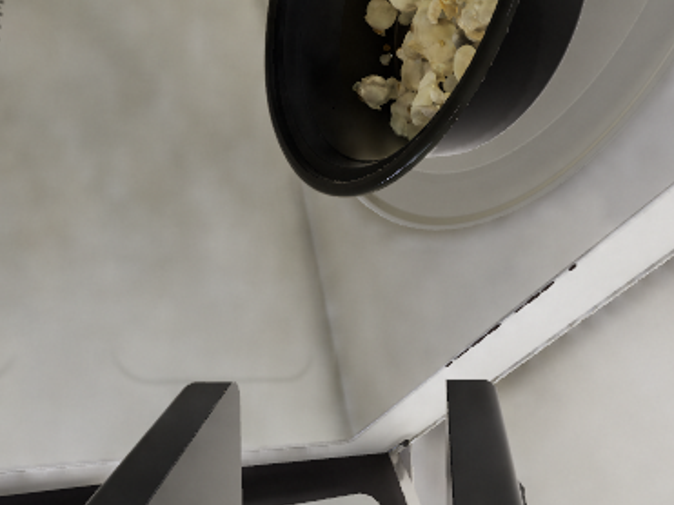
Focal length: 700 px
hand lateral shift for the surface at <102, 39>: Left 16.7 centimetres
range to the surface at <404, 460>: 34.0 centimetres
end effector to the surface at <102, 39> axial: 29.4 centimetres
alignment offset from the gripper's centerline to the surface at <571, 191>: Right 5.8 centimetres, then up 1.3 centimetres
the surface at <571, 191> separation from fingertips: 15.6 centimetres
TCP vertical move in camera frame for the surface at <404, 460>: Down
